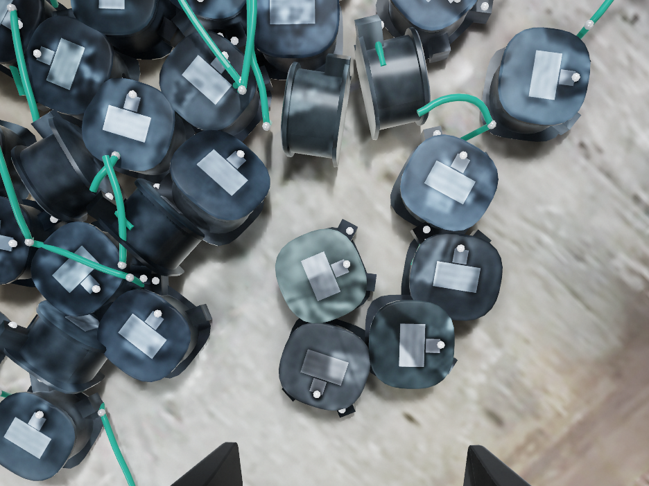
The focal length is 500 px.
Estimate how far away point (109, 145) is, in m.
0.188
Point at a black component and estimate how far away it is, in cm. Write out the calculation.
Location: (427, 273)
Endpoints: (404, 264), (501, 280)
Apparent size = √((501 − 404)² + (280 − 264)²) = 98 px
Real size ≈ 4.0 cm
Depth = focal length × real size ÷ apparent size = 500 × 4.0 ÷ 98 = 20.4 cm
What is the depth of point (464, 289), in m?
0.189
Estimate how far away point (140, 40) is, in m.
0.196
